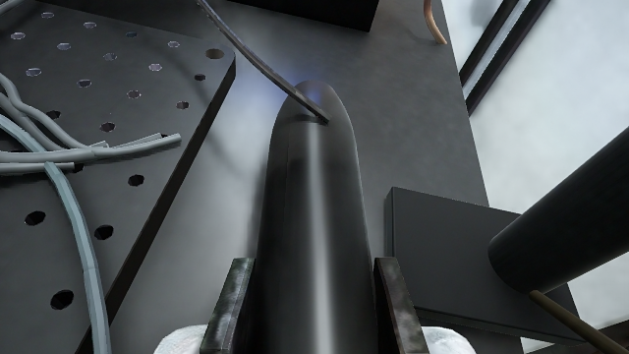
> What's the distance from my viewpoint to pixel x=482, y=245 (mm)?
156 mm.
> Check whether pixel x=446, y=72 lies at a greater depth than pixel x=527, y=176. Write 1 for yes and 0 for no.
0
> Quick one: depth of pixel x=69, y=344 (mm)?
102 mm.
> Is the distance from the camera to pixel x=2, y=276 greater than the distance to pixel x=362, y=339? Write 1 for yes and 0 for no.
1
